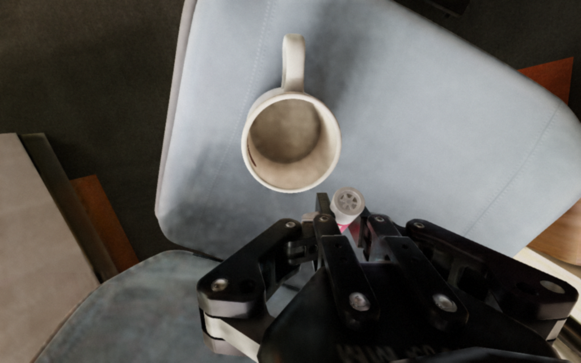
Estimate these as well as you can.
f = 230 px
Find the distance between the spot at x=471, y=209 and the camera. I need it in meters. 0.313 meters
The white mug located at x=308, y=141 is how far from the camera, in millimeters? 301 millimeters
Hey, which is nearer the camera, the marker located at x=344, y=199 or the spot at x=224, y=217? The marker located at x=344, y=199
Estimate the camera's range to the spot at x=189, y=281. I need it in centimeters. 31.8 centimeters
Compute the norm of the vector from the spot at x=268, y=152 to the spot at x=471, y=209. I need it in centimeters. 28.3 centimeters
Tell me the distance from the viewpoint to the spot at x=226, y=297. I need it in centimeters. 7.5 centimeters
